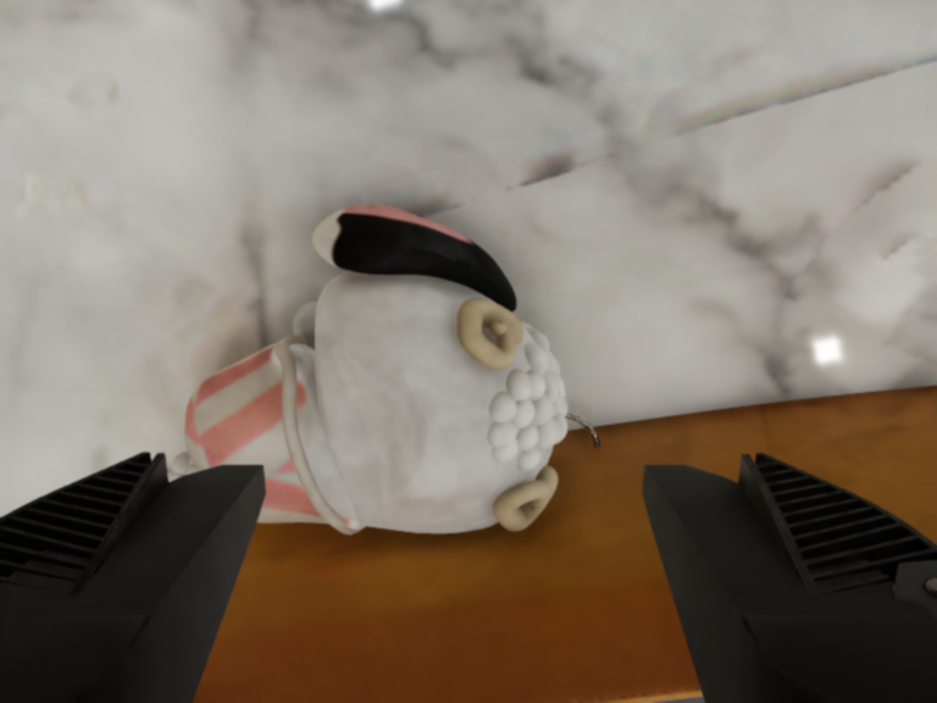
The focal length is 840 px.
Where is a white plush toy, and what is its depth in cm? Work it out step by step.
Position in the image: (389, 410)
Opposite edges: (318, 523), (504, 274)
Size in pixels = √((504 - 318)² + (523 - 274)²) = 311 px
True size ≈ 9.1 cm
Distance from the camera = focal length × true size / size in pixels = 840 × 9.1 / 311 = 24.6 cm
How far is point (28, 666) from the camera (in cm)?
10.6
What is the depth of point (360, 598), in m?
0.246
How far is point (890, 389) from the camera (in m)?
0.296
